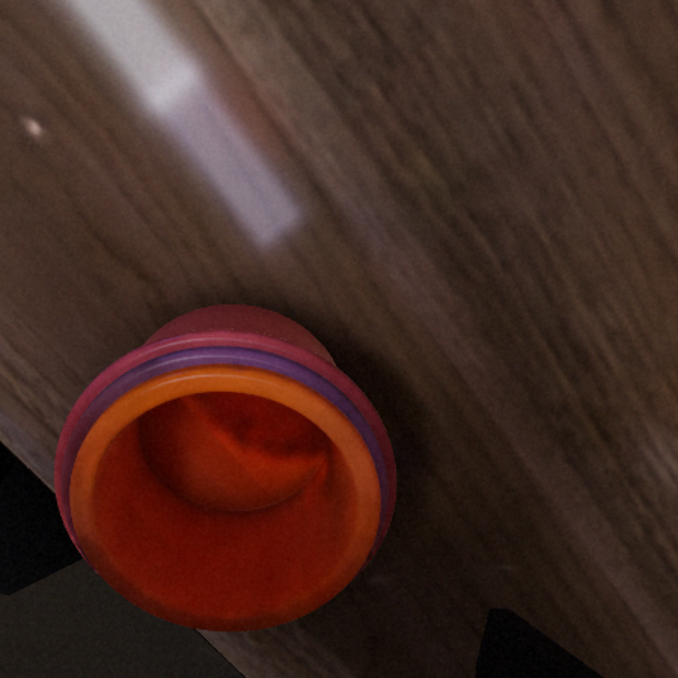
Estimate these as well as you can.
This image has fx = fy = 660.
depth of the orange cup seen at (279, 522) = 6.2 inches.
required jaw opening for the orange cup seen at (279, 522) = 2.3 inches.
